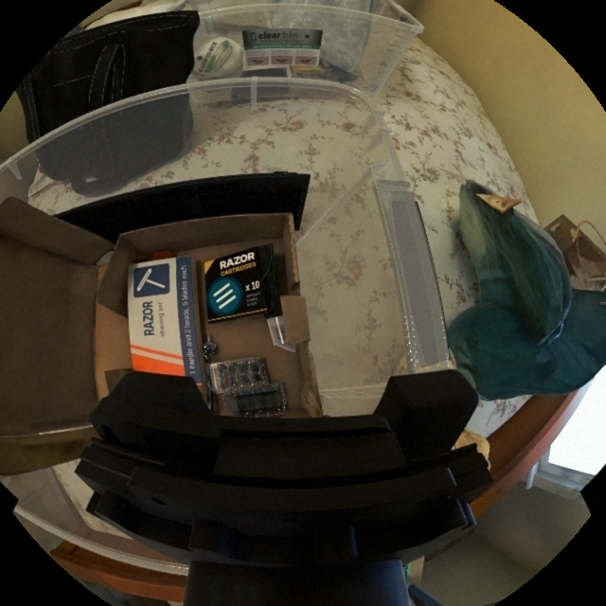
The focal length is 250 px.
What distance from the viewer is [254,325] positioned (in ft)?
1.18

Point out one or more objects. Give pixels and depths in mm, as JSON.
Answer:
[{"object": "teal green bag", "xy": [538, 297], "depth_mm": 190}, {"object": "razor cartridge box", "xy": [238, 283], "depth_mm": 339}]

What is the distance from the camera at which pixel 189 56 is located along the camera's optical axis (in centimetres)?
20.7

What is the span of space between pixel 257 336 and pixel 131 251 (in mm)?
242

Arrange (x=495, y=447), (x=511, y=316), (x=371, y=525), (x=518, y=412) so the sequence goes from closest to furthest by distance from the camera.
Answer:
(x=371, y=525) → (x=511, y=316) → (x=495, y=447) → (x=518, y=412)

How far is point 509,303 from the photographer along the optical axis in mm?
286

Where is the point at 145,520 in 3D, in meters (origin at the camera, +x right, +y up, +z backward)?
(-0.030, -0.041, -0.026)

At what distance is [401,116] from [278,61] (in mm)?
352

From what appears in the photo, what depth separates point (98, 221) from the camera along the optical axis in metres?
0.26

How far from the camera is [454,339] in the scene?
35.8 centimetres

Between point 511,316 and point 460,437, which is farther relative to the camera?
point 511,316

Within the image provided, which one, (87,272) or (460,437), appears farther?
(87,272)

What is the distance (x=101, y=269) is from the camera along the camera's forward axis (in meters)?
0.33

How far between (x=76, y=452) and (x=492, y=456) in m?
0.73

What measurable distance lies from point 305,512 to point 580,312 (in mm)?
459

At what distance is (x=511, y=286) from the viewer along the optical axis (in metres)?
0.28

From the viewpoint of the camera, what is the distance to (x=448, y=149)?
498mm

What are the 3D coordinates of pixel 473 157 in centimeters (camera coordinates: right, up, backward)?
(50.4, 42.8, -51.5)
